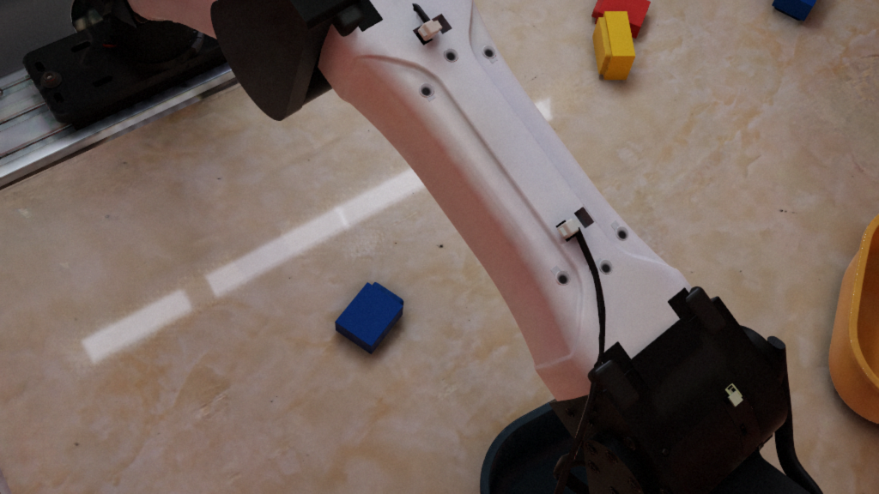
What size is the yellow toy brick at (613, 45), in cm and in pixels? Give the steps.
Actual span ≈ 5.8 cm
Edges: (608, 11), (619, 79)
Span in pixels = √((619 − 608)² + (79 − 11)²) = 69 px
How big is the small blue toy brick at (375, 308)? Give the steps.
Actual span ≈ 4.5 cm
Edges: (351, 340), (390, 290)
Span in pixels = √((390 − 351)² + (340 − 290)²) = 63 px
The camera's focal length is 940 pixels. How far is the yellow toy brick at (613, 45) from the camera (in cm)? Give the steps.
Distance from the camera = focal length × actual span / span in pixels = 940 × 5.8 / 69 = 79.0 cm
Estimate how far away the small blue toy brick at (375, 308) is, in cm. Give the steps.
Distance from the camera = focal length × actual span / span in pixels = 940 × 4.5 / 63 = 67.1 cm
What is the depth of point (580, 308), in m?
0.37
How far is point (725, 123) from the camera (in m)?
0.79
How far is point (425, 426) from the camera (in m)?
0.65
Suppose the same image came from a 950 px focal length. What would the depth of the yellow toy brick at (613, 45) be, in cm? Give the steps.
Distance from the camera = focal length × actual span / span in pixels = 950 × 5.8 / 69 = 79.9 cm
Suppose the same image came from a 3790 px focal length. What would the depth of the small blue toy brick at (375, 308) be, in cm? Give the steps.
Distance from the camera = focal length × actual span / span in pixels = 3790 × 4.5 / 63 = 270.7 cm
